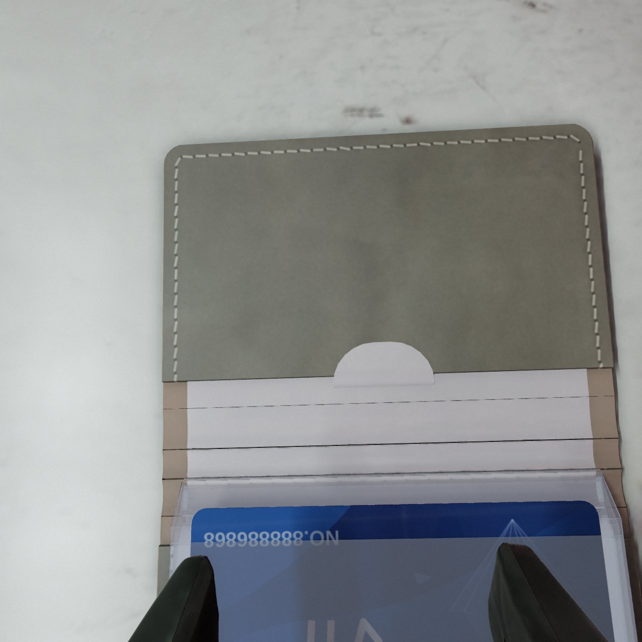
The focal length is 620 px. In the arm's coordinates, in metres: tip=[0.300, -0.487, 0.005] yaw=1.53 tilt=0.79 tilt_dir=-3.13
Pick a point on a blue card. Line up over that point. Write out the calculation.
Blue card: pixel (291, 518)
Spot straight below the gripper: (350, 546)
Error right in the picture: about -0.012 m
Error up in the picture: about 0.006 m
Picture right, in the arm's axes = (cos(yaw), sin(yaw)) = (cos(1.53), sin(1.53)) = (0.041, 0.999)
Picture up, in the arm's axes = (-sin(yaw), cos(yaw)) = (-0.999, 0.041)
Move = error right * picture right + error up * picture up = -0.012 * (0.041, 0.999) + 0.006 * (-0.999, 0.041) = (-0.006, -0.012) m
Target = tip + move = (0.300, -0.487) + (-0.006, -0.012) = (0.294, -0.499) m
Distance to move = sqrt((-0.006)^2 + (-0.012)^2) = 0.013 m
Lined up to begin with (within 0.02 m)? 0.013 < 0.02, so yes
